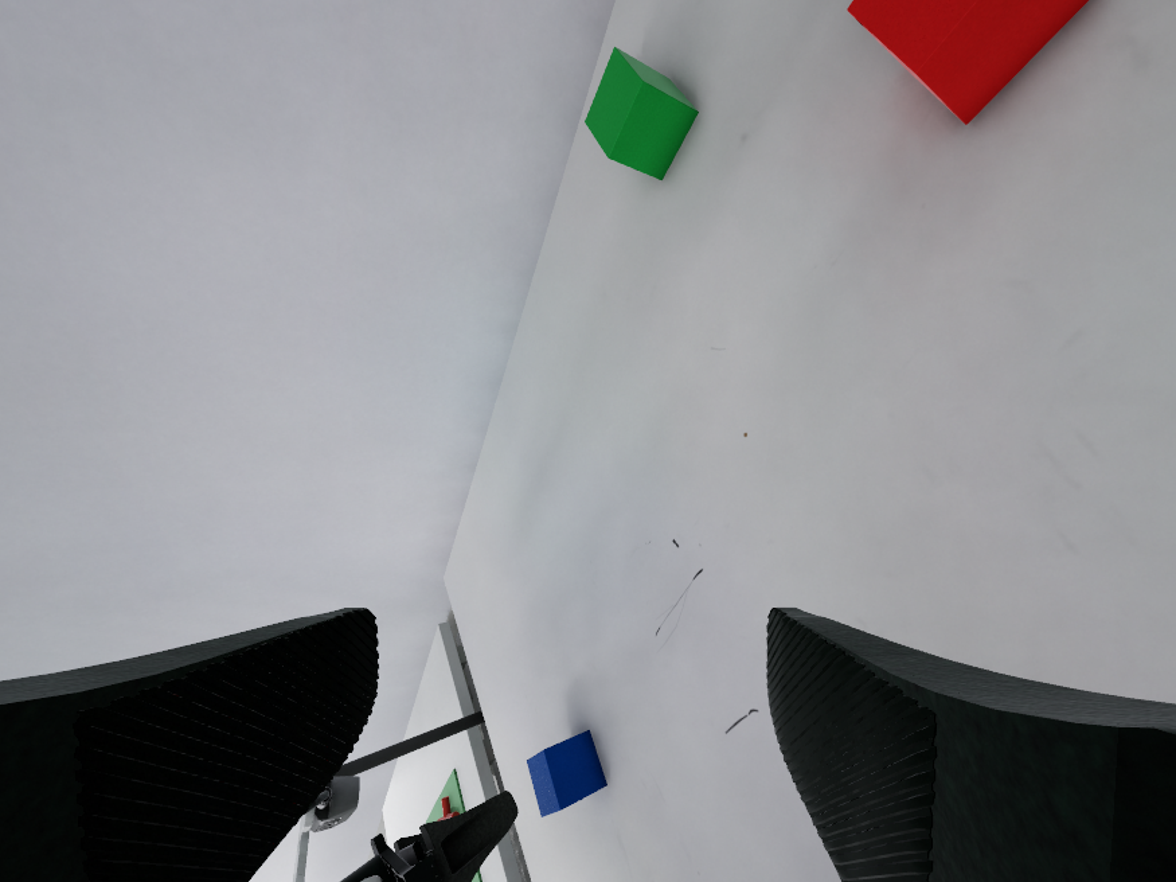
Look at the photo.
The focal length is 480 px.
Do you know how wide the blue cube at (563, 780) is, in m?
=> Maybe 0.066 m.
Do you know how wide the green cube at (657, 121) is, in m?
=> Maybe 0.069 m.
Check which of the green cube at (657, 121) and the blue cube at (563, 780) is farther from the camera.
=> The blue cube is the farther one.
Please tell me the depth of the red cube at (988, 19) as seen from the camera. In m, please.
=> Maybe 0.167 m.
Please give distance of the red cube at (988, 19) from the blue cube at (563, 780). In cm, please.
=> Roughly 54.4 cm.
